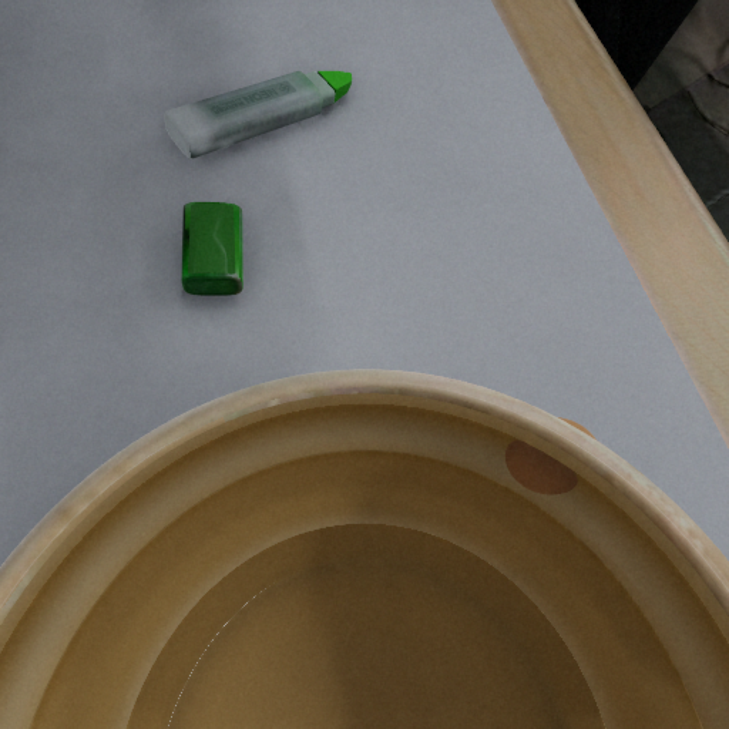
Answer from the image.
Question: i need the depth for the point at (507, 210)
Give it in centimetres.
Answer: roughly 28.4 cm

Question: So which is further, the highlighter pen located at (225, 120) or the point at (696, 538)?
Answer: the highlighter pen located at (225, 120)

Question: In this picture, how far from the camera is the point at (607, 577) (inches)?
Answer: roughly 3.9 in

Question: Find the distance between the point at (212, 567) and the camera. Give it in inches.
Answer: roughly 4.7 in

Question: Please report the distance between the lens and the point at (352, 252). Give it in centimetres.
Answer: roughly 25.1 cm

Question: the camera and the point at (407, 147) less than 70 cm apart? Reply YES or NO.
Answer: YES

